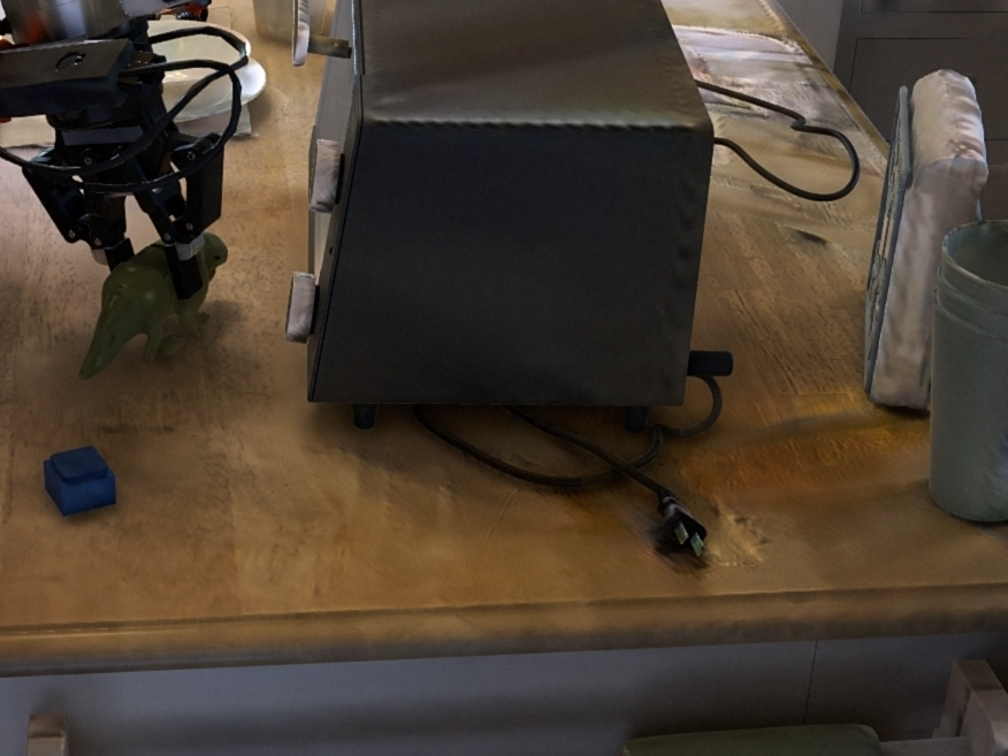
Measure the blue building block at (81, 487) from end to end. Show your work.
Physical size: about 3.6 cm
Endpoints: (72, 450), (87, 510)
Apparent size = sqrt((87 - 72)^2 + (510 - 450)^2) = 62 px
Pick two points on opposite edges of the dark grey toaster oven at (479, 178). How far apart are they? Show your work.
Physical size: about 23.0 cm
Endpoints: (308, 176), (709, 181)
Apparent size = sqrt((709 - 308)^2 + (181 - 176)^2) = 401 px
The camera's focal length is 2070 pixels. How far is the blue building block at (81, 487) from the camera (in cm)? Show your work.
Distance = focal length * physical size / apparent size = 2070 * 3.6 / 62 = 120.2 cm
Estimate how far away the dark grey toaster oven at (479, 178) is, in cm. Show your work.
Distance = focal length * physical size / apparent size = 2070 * 23.0 / 401 = 118.7 cm
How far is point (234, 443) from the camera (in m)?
1.24
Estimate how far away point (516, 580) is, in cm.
113.0
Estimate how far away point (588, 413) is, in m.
1.29
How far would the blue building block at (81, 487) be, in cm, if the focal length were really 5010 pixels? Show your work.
Distance = focal length * physical size / apparent size = 5010 * 3.6 / 62 = 290.9 cm
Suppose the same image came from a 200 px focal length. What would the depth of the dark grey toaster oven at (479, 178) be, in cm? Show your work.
Distance = focal length * physical size / apparent size = 200 * 23.0 / 401 = 11.5 cm
